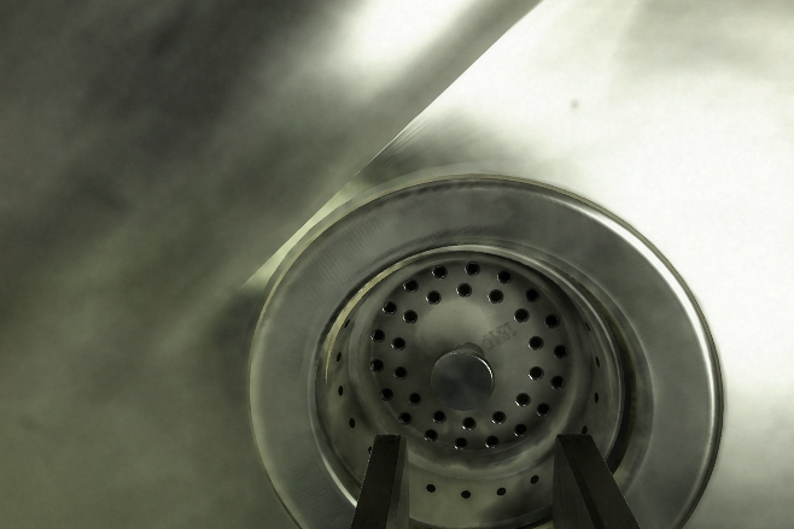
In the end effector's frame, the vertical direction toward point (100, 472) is down.
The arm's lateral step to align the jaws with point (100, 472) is 10.4 centimetres left.
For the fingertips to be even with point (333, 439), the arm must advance 2.7 centimetres.
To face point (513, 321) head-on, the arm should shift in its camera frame up.
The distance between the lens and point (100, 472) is 12.2 centimetres.
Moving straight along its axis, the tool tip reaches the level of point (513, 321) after 4.6 centimetres.
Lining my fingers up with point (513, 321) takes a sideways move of 1.2 centimetres right.
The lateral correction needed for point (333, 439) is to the left.
